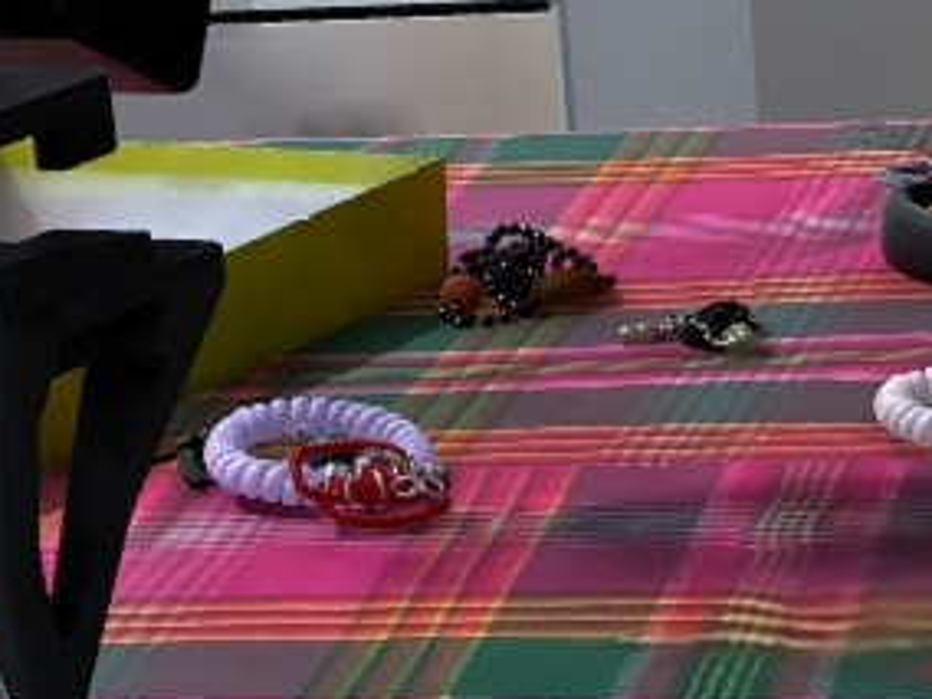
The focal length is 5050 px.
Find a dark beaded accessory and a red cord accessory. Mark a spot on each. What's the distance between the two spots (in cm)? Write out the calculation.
Dark beaded accessory: pixel (513, 280), depth ~ 134.1 cm
Red cord accessory: pixel (385, 484), depth ~ 114.9 cm
Difference across the image ~ 5.2 cm
Depth difference = 134.1 - 114.9 = 19.2 cm
Distance = sqrt(difference across the image**2 + depth difference**2) = sqrt(5.2**2 + 19.2**2) = 19.9 cm
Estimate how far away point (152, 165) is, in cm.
142.2
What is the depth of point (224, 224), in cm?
141.3
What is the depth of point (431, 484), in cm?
115.0
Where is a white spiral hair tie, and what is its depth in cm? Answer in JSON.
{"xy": [910, 392], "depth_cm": 121.0}
